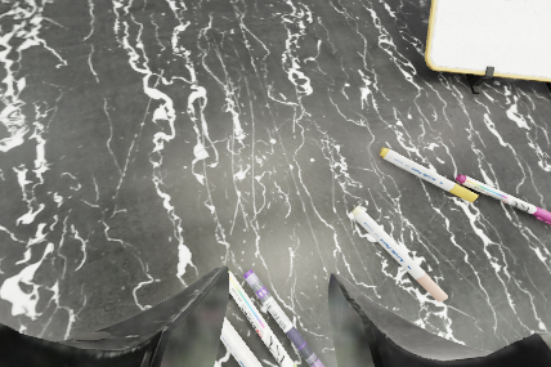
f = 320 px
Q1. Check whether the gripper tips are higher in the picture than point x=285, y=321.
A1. yes

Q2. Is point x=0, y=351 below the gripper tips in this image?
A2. yes

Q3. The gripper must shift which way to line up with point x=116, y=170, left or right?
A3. left

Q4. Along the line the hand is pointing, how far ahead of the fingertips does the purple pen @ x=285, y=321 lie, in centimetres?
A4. 5.2 centimetres

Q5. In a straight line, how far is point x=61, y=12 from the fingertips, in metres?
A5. 0.414 metres

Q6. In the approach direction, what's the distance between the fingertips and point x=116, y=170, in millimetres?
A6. 158 millimetres

